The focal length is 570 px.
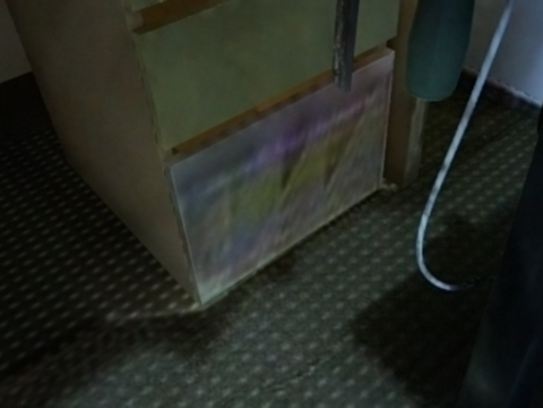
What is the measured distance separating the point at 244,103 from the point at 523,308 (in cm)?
42.1

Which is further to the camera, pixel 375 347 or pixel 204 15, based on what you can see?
pixel 375 347

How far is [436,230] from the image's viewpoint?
995 mm

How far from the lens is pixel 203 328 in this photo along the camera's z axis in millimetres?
879

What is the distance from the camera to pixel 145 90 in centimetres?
64.7

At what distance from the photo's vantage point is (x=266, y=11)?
679mm

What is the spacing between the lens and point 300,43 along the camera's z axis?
2.436 feet

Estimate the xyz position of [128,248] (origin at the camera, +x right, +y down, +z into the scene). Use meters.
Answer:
(-0.253, 0.079, 1.013)

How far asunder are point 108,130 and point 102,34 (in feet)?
0.663

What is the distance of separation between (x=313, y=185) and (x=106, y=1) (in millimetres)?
443

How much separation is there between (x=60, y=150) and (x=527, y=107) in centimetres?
100.7

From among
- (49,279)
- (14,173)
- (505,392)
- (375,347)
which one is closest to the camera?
(505,392)

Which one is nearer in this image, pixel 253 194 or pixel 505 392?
pixel 505 392

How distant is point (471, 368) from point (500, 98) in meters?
0.855

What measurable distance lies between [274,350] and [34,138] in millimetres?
780

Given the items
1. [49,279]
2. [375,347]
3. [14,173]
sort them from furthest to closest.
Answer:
[14,173] > [49,279] > [375,347]

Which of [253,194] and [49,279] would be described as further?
[49,279]

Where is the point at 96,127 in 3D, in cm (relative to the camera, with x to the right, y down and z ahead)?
(-26.9, -11.8, 88.5)

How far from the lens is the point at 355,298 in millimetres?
900

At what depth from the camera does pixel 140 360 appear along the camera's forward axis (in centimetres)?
84.3

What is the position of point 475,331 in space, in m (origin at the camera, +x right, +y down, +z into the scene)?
(0.302, 0.188, 0.841)

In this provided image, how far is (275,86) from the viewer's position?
0.754 meters

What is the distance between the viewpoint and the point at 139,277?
963 millimetres
